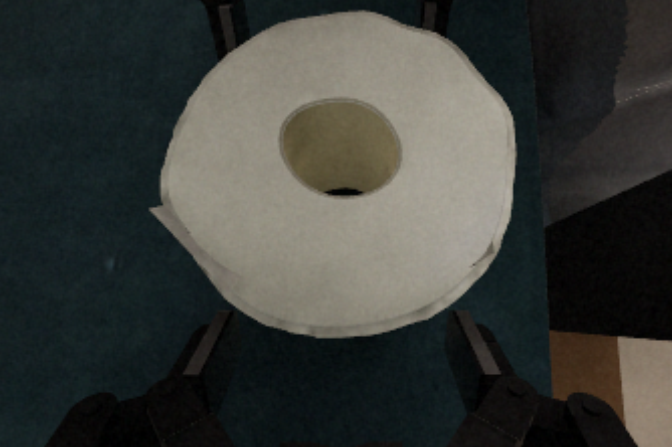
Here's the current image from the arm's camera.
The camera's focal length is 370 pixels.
Prompt: Lateral shift needed to align the end effector with the white roll located at (300, 131)?
Response: The lateral move that lines the hand up with the white roll located at (300, 131) is 0.7 inches left.

Prompt: What's the planar correction from the current tool axis to point (198, 75)?
Response: The lateral and vertical move bringing the gripper in line with point (198, 75) is 4.0 inches left and 3.9 inches up.

Prompt: Tell me the along-axis distance from the gripper's tips to the white roll located at (300, 131).
Response: The axial distance from the jaws to the white roll located at (300, 131) is 0.8 inches.

